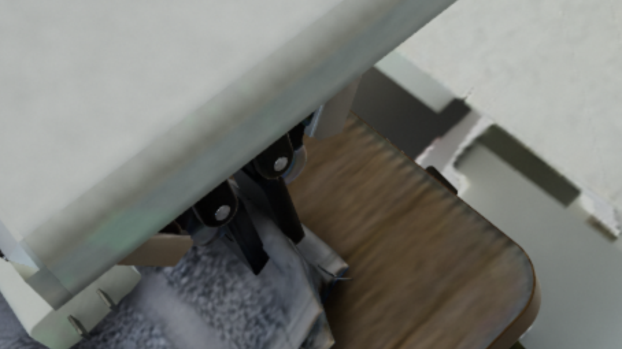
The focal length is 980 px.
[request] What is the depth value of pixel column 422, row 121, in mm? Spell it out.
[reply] one thousand one hundred ninety-one millimetres
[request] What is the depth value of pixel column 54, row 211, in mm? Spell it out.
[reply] one hundred fifteen millimetres
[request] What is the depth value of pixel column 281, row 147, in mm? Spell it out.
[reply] two hundred seventy-nine millimetres
